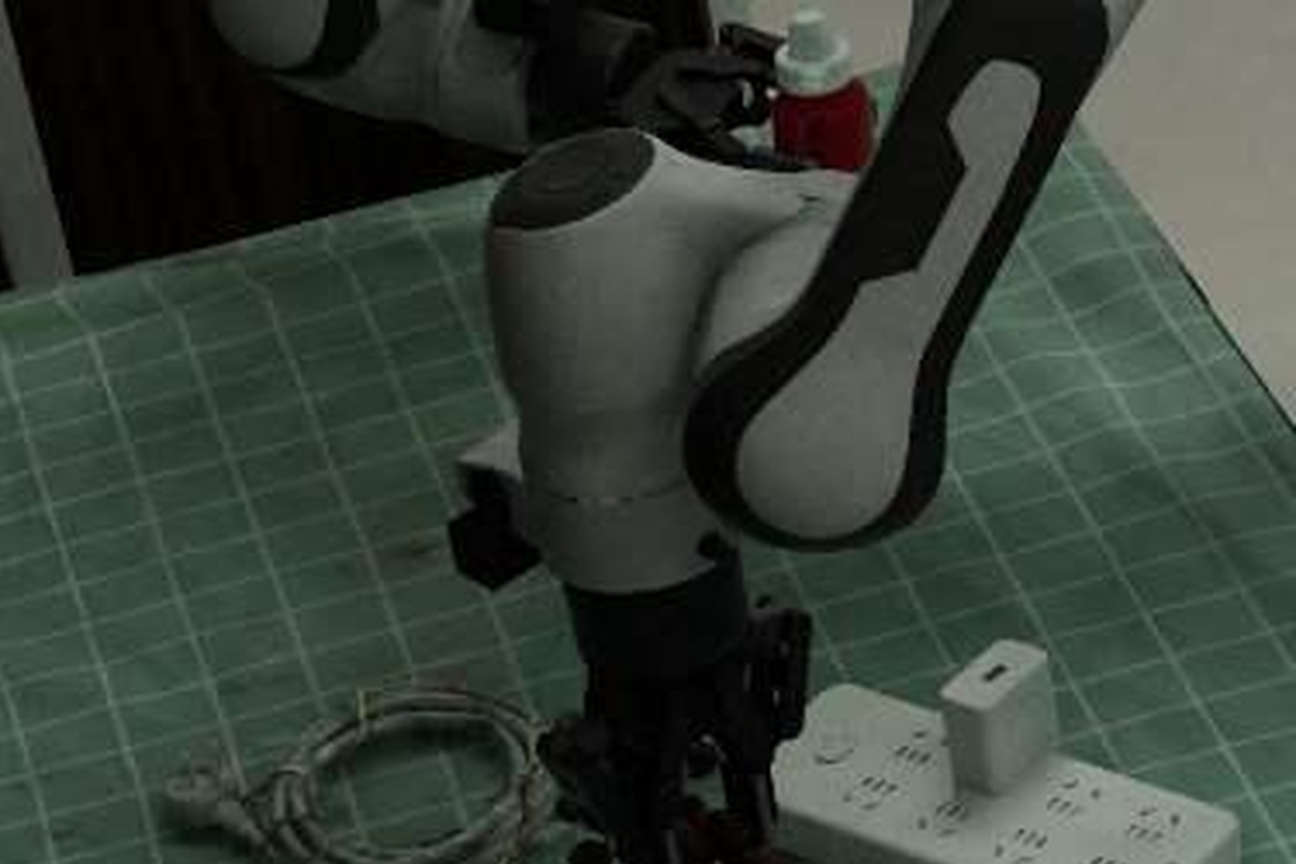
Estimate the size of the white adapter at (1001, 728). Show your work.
Real span ~ 6.4 cm
Edges: (988, 646), (1011, 787)
Span in the image = sqrt((1011 - 988)**2 + (787 - 646)**2) = 143 px
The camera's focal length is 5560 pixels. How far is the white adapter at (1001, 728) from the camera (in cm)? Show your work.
Distance = focal length * real span / span in the image = 5560 * 6.4 / 143 = 248.8 cm
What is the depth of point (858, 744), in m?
2.559
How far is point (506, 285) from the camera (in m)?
2.206
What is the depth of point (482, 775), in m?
2.651
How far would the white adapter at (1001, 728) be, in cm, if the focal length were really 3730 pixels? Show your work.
Distance = focal length * real span / span in the image = 3730 * 6.4 / 143 = 166.9 cm
